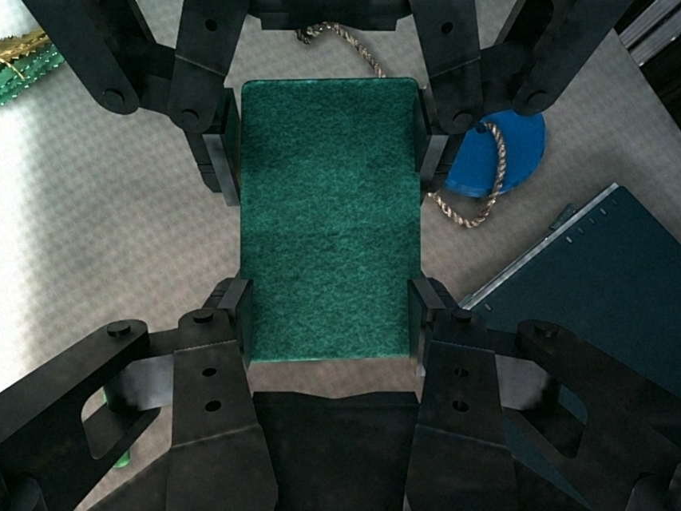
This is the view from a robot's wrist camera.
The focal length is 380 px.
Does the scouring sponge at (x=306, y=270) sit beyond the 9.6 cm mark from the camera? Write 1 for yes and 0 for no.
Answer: 1
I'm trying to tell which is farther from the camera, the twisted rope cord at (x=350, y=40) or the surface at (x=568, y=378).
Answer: the twisted rope cord at (x=350, y=40)
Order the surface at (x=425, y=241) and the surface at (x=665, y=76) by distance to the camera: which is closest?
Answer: the surface at (x=425, y=241)
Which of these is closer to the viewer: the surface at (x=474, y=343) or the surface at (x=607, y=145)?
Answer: the surface at (x=474, y=343)
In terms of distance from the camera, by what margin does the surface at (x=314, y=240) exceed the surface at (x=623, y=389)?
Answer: 5.0 cm
